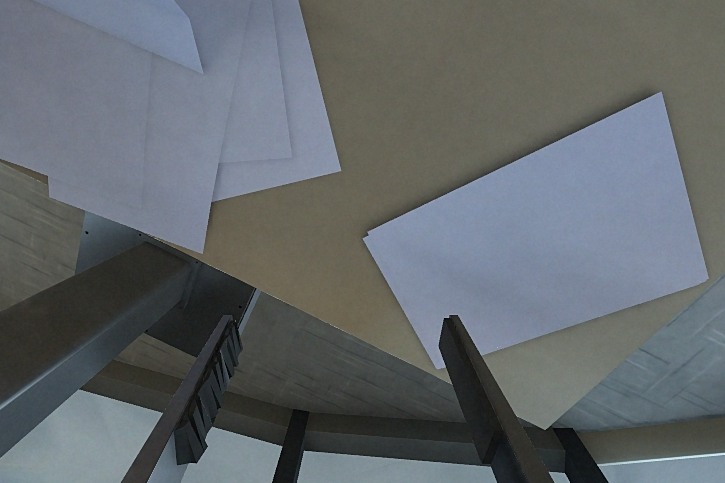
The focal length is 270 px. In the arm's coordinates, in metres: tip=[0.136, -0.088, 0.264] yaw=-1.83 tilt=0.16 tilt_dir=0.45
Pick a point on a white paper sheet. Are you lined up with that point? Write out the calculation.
White paper sheet: at (51, 77)
Spot straight below the gripper: (360, 214)
Error right in the image ~ -0.337 m
Error up in the image ~ 0.147 m
Image right, in the arm's axes = (cos(yaw), sin(yaw)) = (cos(-1.83), sin(-1.83)) = (-0.256, -0.967)
Image up, in the arm's axes = (-sin(yaw), cos(yaw)) = (0.967, -0.256)
Move = error right * image right + error up * image up = -0.337 * (-0.256, -0.967) + 0.147 * (0.967, -0.256) = (0.228, 0.288) m
Target = tip + move = (0.136, -0.088) + (0.228, 0.288) = (0.364, 0.200) m
Distance to move = sqrt(0.228**2 + 0.288**2) = 0.367 m
Lined up (within 0.02 m)? 0.367 >= 0.02, so no
